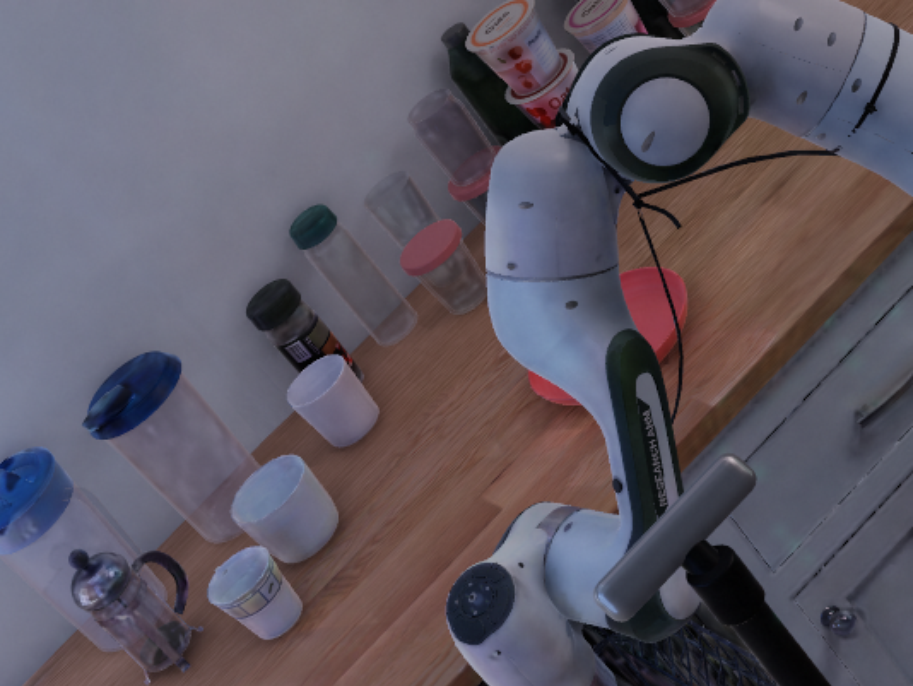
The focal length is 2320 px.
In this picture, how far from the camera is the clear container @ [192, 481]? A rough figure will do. ~2.7 meters
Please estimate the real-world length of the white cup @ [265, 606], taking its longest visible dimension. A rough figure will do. ~0.1 meters
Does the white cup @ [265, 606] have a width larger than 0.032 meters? yes
